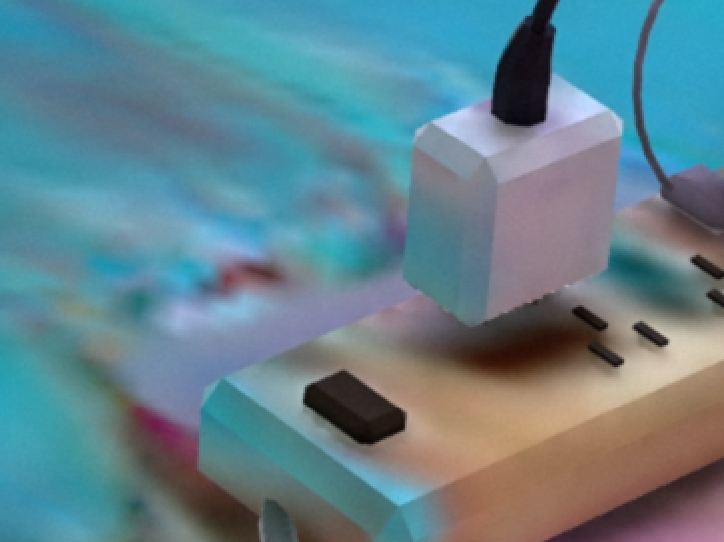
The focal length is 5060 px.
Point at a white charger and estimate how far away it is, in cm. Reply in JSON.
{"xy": [527, 214], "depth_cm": 96.7}
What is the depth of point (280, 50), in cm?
109.2
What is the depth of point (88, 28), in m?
1.092
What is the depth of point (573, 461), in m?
0.961
